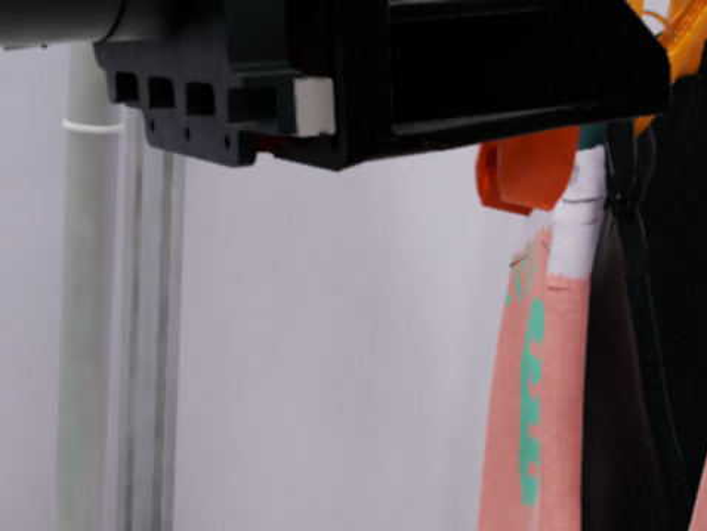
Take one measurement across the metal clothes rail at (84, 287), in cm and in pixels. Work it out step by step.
Real size ≈ 2.2 cm
Edge pixels: (60, 287), (113, 288)
Size in the image = sqrt((113 - 60)^2 + (288 - 287)^2) = 53 px
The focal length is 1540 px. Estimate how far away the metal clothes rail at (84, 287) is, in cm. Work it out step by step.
Distance = focal length * real size / size in the image = 1540 * 2.2 / 53 = 63.9 cm
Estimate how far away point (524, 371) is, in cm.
41.9
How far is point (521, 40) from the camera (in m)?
0.286
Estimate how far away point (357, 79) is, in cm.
25.0
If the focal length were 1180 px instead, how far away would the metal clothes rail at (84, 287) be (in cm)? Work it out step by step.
Distance = focal length * real size / size in the image = 1180 * 2.2 / 53 = 49.0 cm
